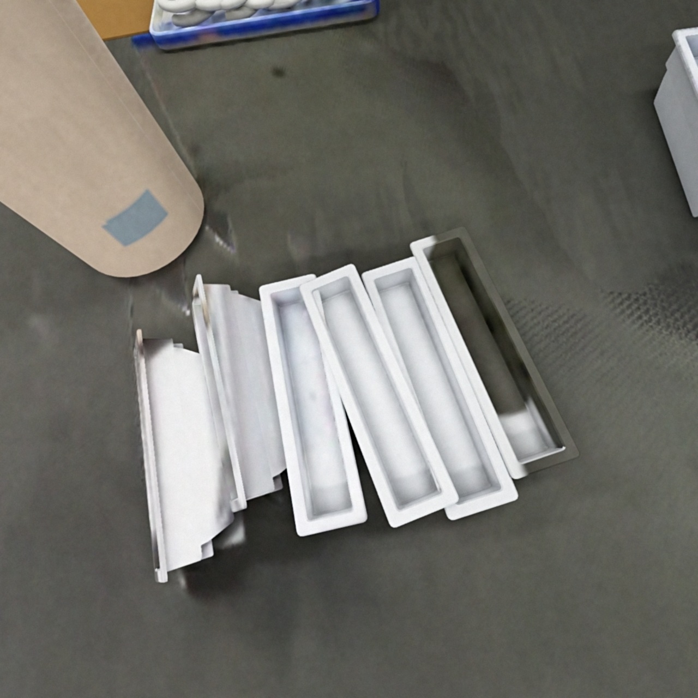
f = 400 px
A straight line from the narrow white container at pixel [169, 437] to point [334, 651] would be 14 centimetres long.
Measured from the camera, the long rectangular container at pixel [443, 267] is 24 centimetres away.
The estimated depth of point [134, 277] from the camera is 29 centimetres.
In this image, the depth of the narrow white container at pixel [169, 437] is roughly 22 centimetres.
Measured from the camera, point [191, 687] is 21 centimetres away.
